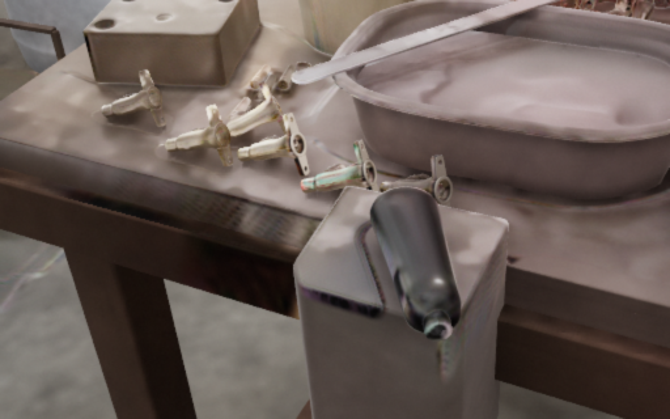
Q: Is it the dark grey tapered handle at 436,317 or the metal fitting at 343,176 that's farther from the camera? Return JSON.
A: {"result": "metal fitting"}
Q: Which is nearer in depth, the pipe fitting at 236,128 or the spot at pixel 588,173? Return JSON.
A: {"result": "spot at pixel 588,173"}
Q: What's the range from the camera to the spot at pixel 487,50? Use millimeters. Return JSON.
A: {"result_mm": 540}
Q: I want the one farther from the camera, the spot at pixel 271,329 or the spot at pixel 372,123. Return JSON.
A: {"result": "spot at pixel 271,329"}
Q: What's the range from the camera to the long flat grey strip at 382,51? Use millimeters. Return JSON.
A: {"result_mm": 512}
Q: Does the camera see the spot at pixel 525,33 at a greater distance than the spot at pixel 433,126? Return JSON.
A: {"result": true}
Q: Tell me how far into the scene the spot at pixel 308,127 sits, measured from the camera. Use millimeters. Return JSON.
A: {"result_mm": 553}
